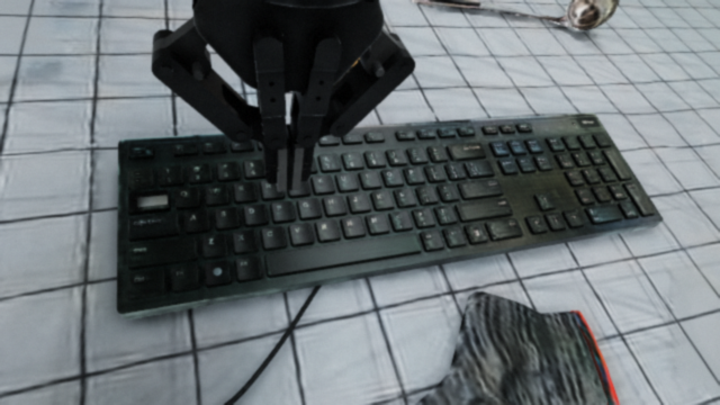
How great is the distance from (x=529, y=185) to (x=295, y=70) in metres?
0.246

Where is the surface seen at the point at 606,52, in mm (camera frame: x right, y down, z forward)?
(330, -201, 566)

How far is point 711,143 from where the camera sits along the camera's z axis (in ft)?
1.604

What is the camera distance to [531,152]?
384mm

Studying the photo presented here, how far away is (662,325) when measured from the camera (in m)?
0.328

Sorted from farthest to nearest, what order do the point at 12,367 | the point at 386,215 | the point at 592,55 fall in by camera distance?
the point at 592,55, the point at 386,215, the point at 12,367

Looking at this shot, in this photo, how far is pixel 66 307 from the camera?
25.1cm

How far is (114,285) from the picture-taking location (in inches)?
10.38

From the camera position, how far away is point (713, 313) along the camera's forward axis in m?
0.345

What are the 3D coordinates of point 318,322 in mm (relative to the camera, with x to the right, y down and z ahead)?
(-27, 78, 276)

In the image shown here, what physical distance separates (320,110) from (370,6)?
55 millimetres

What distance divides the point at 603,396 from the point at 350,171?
9.09 inches

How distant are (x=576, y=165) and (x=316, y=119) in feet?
0.914

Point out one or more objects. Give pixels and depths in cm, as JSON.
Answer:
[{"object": "black keyboard", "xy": [475, 179], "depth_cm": 35.5}]

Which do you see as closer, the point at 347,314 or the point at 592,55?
the point at 347,314

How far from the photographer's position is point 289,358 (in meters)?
0.259

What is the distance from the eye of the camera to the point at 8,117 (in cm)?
32.0

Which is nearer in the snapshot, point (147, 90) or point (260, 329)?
point (260, 329)
